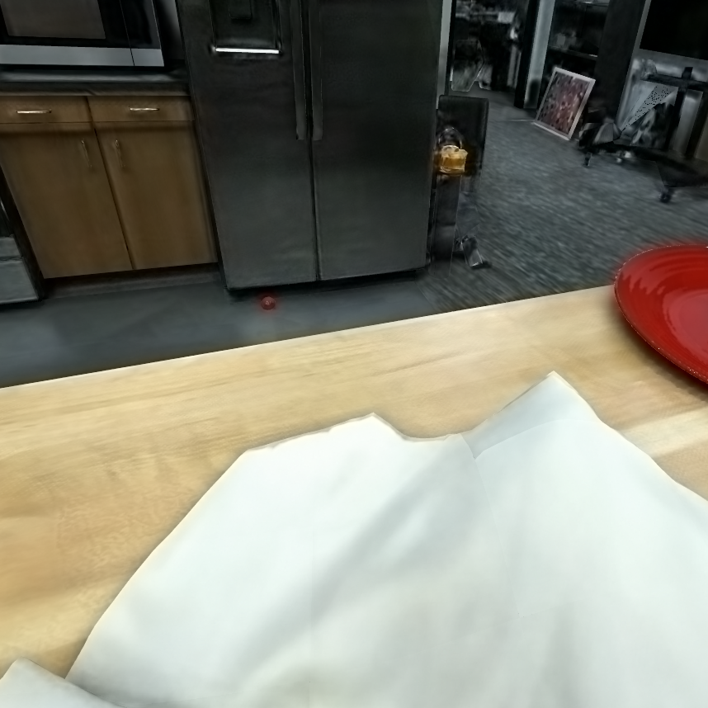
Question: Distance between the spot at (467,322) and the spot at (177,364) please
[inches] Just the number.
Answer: 9.0

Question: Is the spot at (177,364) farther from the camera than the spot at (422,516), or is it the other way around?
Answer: spot at (177,364)

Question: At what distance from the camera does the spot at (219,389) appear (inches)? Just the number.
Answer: 14.9

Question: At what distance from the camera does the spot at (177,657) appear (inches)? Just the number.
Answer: 8.9

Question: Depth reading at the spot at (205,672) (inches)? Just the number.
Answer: 8.7

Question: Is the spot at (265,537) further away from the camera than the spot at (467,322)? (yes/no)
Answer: no

